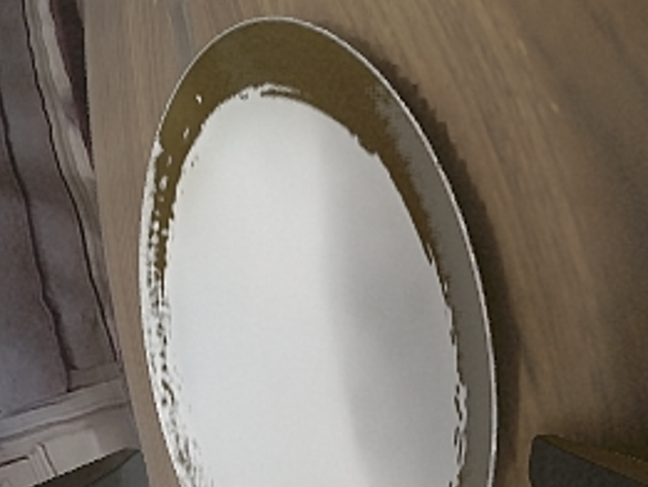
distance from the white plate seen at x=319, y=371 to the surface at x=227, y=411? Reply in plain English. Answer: Going straight from the white plate seen at x=319, y=371 to the surface at x=227, y=411 covers 9.1 centimeters.
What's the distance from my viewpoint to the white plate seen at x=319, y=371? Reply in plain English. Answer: The white plate seen at x=319, y=371 has a depth from the camera of 17.1 centimeters.
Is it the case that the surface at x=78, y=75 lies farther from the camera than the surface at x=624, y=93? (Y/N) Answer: Y.
